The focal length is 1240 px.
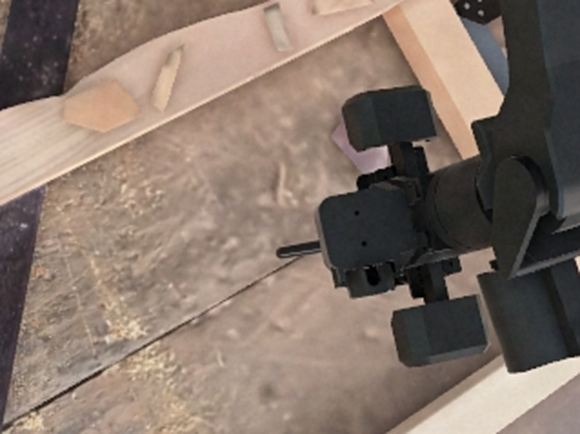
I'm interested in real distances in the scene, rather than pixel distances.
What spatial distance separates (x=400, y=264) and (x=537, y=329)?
105 mm

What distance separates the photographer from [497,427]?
96.9 centimetres

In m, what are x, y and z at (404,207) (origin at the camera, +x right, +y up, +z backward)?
(0.073, 0.006, -0.805)

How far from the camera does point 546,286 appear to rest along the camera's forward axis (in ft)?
2.423

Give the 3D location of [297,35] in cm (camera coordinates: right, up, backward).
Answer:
(0.6, 14.1, -95.8)

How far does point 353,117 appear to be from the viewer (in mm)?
850

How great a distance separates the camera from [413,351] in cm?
83.2

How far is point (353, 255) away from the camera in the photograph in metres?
0.799

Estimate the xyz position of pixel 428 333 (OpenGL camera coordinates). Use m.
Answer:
(0.089, -0.075, -0.830)

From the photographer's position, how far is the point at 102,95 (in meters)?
0.877

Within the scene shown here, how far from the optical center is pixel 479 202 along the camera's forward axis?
2.436 ft

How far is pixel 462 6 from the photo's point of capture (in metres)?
1.053

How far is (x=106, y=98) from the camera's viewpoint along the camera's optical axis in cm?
87.7
